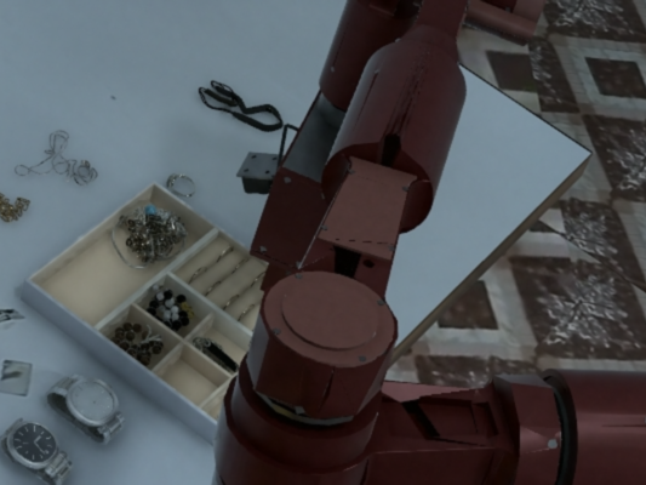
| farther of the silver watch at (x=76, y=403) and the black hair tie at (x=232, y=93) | The black hair tie |
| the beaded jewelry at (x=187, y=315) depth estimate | 1.3 m |
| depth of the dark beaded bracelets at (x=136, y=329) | 1.3 m |
